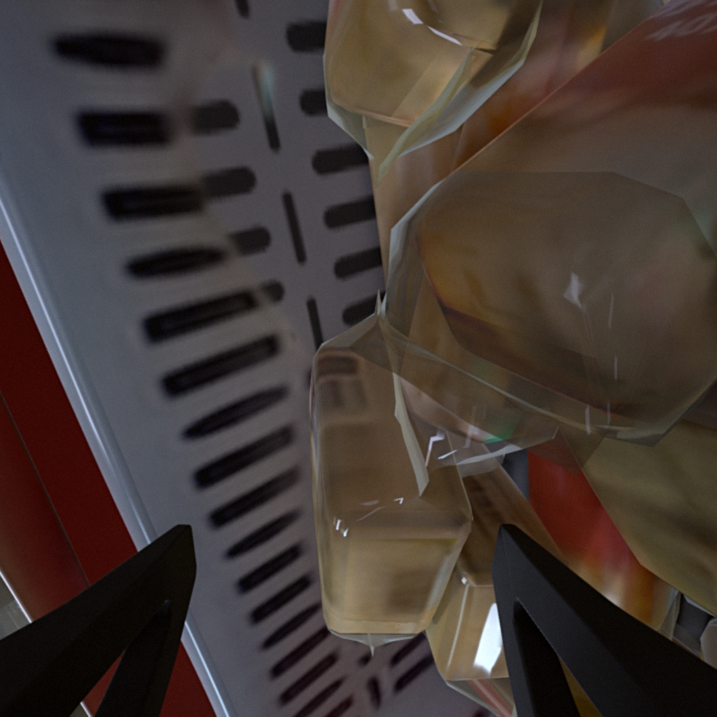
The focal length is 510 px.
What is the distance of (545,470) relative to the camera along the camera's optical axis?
0.135m

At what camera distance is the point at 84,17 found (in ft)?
0.337

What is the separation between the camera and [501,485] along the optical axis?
0.477ft

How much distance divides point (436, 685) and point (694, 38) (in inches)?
10.39

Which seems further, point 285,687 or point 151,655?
point 285,687

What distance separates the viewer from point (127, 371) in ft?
0.402

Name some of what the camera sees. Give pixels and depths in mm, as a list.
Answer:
- wrapped snack (397, 524): 91 mm

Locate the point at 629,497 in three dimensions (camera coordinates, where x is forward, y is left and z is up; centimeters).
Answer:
(9.4, -5.0, -2.6)

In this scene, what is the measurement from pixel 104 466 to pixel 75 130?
0.080 metres

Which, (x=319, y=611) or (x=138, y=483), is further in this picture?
(x=319, y=611)

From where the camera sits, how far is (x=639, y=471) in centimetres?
8.6

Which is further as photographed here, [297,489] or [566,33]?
[297,489]

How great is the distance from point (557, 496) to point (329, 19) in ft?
0.400

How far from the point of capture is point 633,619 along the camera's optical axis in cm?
7.0

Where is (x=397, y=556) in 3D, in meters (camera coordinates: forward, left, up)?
(0.101, -0.008, -0.040)

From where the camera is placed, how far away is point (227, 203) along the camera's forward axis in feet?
0.416

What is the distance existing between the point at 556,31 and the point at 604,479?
8.2 cm

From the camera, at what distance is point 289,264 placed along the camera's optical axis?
5.52 inches
